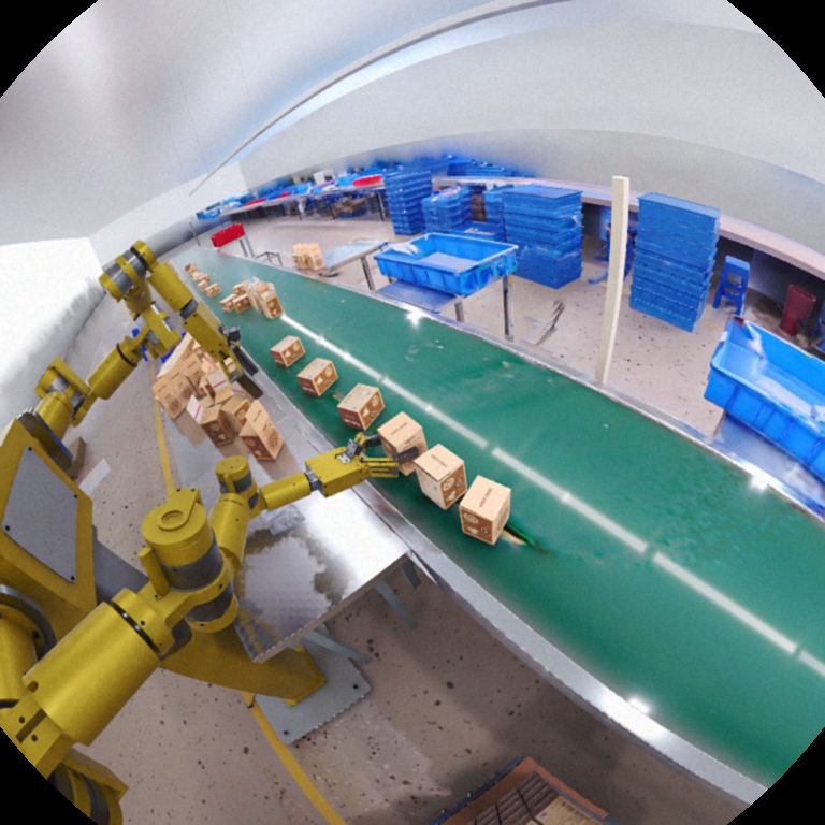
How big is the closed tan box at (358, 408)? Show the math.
Physical size: about 14.1 cm
Edges: (344, 424), (379, 387)
Apparent size = sqrt((379 - 344)^2 + (424 - 387)^2) = 51 px
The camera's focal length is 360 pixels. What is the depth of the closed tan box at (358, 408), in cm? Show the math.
Depth = focal length * physical size / apparent size = 360 * 14.1 / 51 = 99.5 cm
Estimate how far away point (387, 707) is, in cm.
97.9
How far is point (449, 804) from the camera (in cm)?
66.4
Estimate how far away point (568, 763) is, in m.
0.693
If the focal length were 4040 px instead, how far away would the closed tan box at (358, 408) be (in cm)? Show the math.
Depth = focal length * physical size / apparent size = 4040 * 14.1 / 51 = 1116.9 cm
